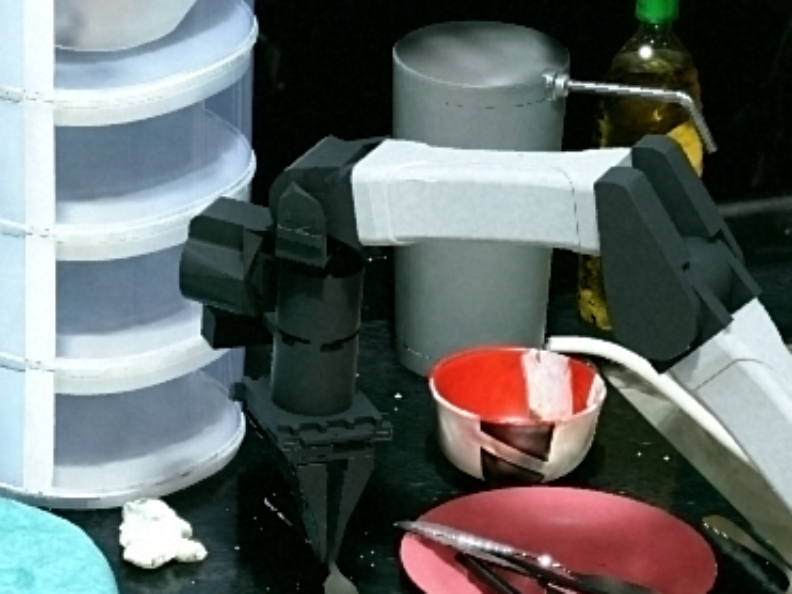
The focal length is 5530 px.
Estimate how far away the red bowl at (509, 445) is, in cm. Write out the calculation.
Real span ~ 11.7 cm
Edge pixels: (433, 418), (597, 418)
Span in pixels = 597 - 433 = 164 px
Distance = focal length * real span / span in pixels = 5530 * 11.7 / 164 = 394.5 cm
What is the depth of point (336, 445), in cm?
373.2
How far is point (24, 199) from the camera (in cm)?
382.9
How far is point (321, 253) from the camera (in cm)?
366.0
